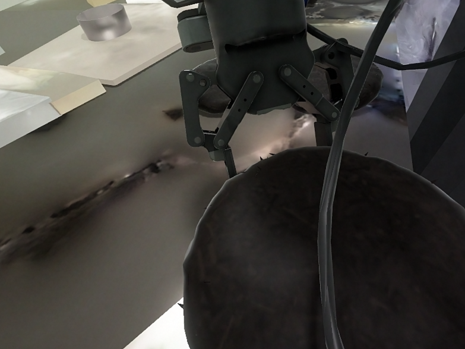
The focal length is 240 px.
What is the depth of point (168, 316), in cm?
26.0
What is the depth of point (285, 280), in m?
0.144
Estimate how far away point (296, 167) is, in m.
0.195
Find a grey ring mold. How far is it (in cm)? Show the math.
Location: (103, 26)
Endpoints: (83, 29), (127, 15)
Size in pixels = sqrt((127 - 83)^2 + (29 - 15)^2) = 46 px
Real size: about 15.5 cm
Depth = focal length * real size / size in pixels = 240 * 15.5 / 46 = 80.9 cm
